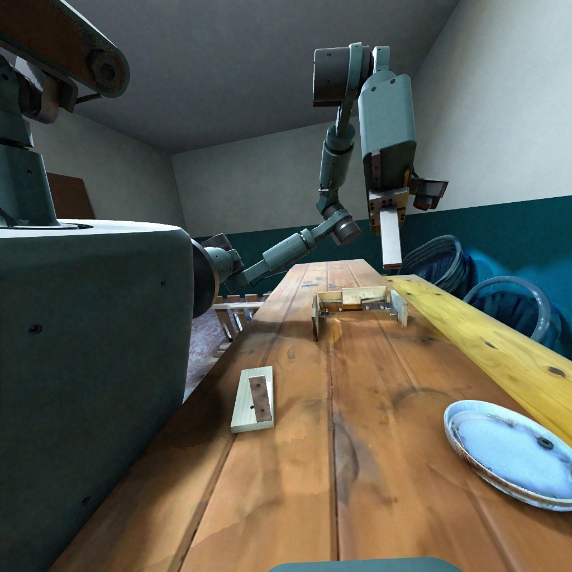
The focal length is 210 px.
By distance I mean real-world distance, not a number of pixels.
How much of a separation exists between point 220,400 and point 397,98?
0.412 m

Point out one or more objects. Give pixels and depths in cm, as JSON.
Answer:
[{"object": "short pale plank", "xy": [257, 402], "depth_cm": 24.7}]

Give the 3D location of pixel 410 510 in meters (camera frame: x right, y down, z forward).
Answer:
(0.104, 0.188, 0.174)

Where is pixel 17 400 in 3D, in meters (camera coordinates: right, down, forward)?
(-0.177, 0.075, 0.137)

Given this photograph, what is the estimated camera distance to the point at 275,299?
0.742 meters

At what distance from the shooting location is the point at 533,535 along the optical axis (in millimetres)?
154

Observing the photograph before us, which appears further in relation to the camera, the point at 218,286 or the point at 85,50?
the point at 218,286

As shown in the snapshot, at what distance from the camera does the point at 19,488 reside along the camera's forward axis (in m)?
0.147

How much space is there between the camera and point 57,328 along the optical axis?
0.496 feet

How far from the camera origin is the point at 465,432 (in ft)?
0.749

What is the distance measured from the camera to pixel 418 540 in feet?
0.517

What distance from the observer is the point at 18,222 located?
17.3 cm

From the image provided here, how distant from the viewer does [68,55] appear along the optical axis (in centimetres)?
16.6

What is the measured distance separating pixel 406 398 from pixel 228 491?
0.783 ft

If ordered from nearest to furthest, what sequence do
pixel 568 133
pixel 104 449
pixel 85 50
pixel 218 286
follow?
pixel 85 50, pixel 104 449, pixel 218 286, pixel 568 133

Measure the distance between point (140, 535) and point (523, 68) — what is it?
207.3cm

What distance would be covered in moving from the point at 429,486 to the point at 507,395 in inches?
7.15

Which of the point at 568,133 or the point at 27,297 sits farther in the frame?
the point at 568,133
